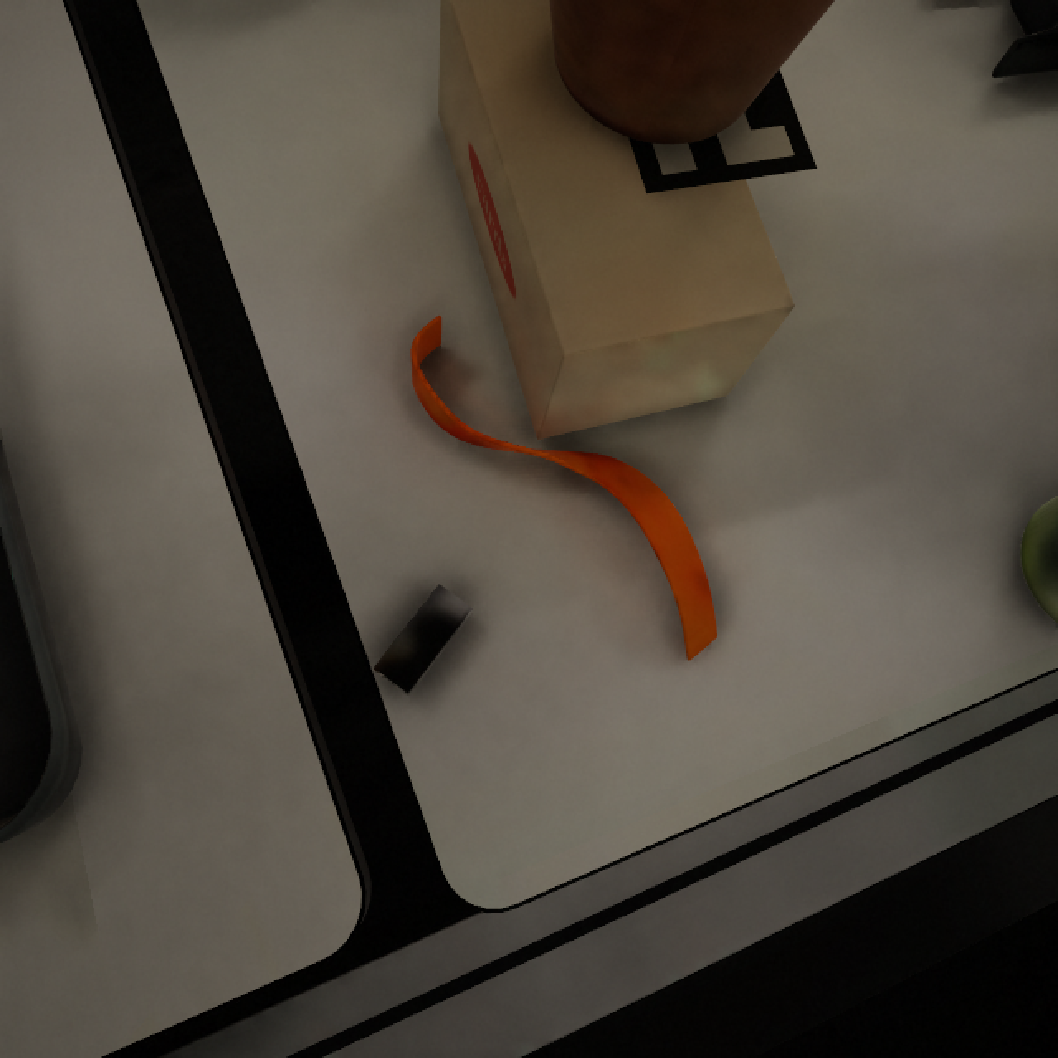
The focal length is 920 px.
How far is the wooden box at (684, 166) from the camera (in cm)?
28.6
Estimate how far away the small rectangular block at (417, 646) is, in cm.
27.3
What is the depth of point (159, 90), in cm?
119.1
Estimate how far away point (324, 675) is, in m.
1.012
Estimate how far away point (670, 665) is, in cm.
29.2
